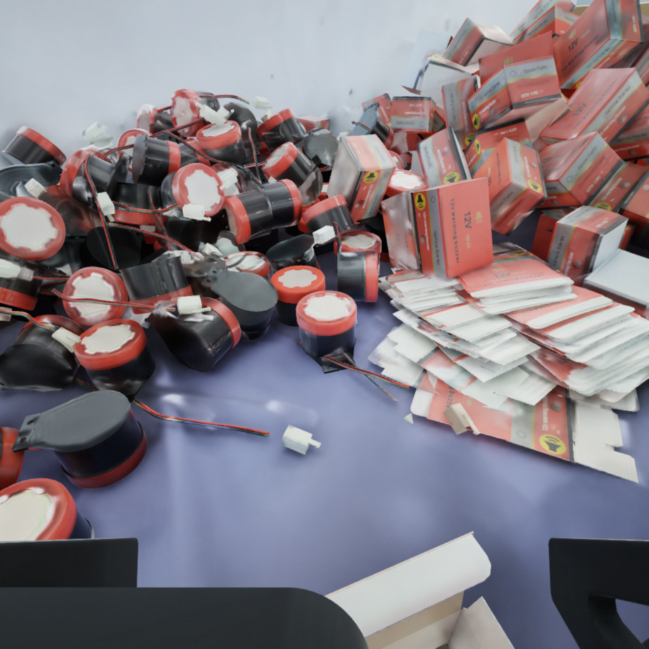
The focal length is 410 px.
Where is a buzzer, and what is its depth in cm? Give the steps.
Location: (92, 423)
Edge pixels: (63, 403), (96, 488)
Apparent size = √((96 - 63)² + (488 - 403)²) = 91 px
Physical size ≈ 6.0 cm
Distance from the camera = focal length × physical size / apparent size = 410 × 6.0 / 91 = 27.0 cm
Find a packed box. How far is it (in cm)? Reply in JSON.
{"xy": [533, 87], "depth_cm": 41.9}
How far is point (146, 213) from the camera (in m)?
0.417
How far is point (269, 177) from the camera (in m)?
0.512
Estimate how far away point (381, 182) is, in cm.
45.7
